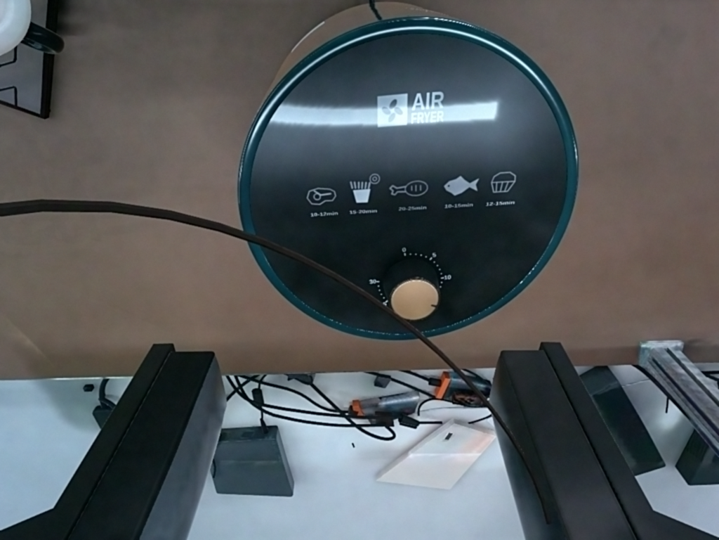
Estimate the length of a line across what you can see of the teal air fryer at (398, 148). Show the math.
Real span: about 20.6 cm
Endpoints: (275, 77), (559, 242)
Span in the image = sqrt((559 - 275)^2 + (242 - 77)^2) = 328 px
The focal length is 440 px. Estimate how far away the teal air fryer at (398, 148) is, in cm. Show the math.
Depth = focal length * real span / span in the image = 440 * 20.6 / 328 = 27.6 cm
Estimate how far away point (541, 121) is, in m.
0.254
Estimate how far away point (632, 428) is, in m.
0.745
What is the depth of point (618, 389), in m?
0.695
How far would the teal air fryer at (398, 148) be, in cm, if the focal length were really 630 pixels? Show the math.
Depth = focal length * real span / span in the image = 630 * 20.6 / 328 = 39.6 cm
